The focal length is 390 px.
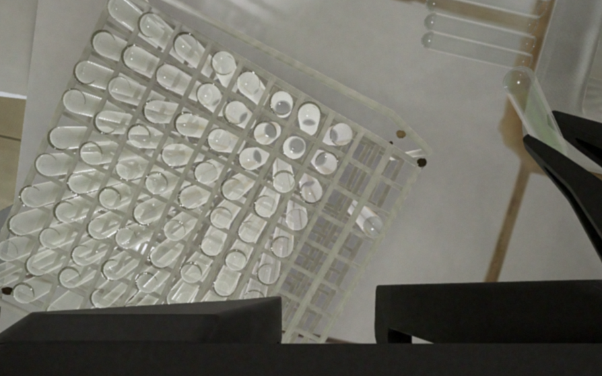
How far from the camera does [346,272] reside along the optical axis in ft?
0.796

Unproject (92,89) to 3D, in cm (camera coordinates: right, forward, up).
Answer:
(-10.7, 19.9, 5.0)

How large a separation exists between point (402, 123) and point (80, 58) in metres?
0.164

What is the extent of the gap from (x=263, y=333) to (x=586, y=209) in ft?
0.479

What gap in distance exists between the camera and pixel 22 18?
9.90 inches

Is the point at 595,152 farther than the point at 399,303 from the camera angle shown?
Yes

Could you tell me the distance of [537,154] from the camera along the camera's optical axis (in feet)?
0.578

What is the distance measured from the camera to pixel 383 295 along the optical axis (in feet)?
0.317

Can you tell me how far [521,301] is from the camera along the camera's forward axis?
0.042m

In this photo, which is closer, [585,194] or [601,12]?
[585,194]

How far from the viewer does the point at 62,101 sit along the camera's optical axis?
0.647 feet

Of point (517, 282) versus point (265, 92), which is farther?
point (265, 92)

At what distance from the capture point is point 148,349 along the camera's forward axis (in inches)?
1.11

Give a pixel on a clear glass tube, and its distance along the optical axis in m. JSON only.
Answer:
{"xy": [538, 117], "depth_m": 0.165}

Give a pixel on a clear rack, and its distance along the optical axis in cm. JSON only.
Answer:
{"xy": [121, 263], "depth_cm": 20.2}

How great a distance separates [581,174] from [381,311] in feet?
0.377

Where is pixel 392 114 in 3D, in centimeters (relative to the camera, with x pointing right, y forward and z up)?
(4.6, 19.9, 3.7)

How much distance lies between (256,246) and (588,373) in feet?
0.621

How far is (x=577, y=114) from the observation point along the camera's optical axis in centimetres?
27.1
